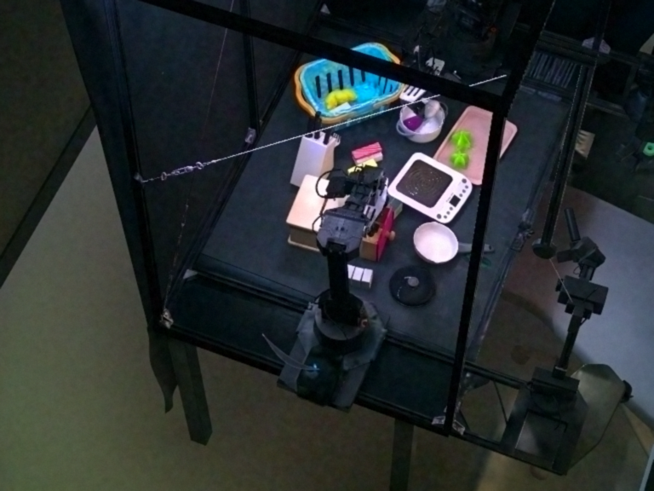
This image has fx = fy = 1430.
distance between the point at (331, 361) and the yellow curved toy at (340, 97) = 0.80m
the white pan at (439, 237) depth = 3.61m
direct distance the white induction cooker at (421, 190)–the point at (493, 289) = 0.32m
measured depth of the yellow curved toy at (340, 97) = 3.79m
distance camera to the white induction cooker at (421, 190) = 3.64m
